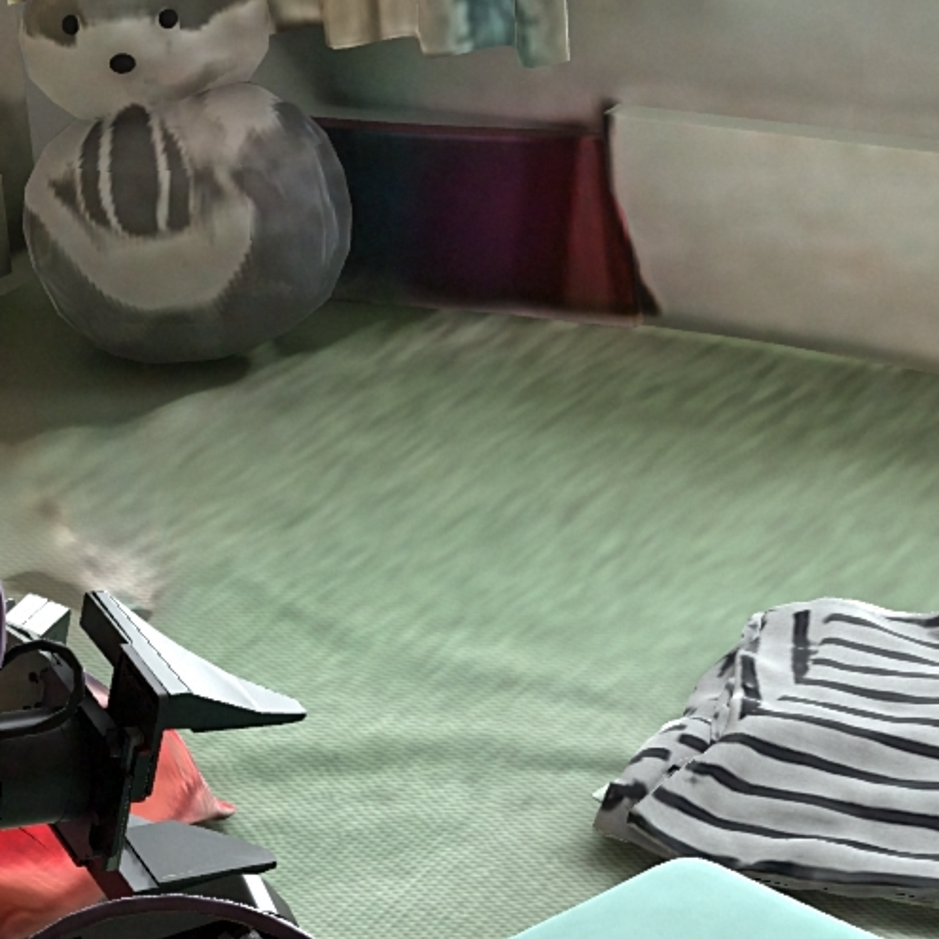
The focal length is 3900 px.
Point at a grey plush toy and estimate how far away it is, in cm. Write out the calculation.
Location: (156, 182)
Edges: (56, 135), (319, 128)
Span in the image = sqrt((319 - 56)**2 + (135 - 128)**2) = 263 px
Actual span ~ 20.4 cm
Depth = focal length * actual span / span in the image = 3900 * 20.4 / 263 = 302.5 cm
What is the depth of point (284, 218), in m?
2.869
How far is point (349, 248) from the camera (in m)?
2.952
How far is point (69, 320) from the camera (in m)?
2.964
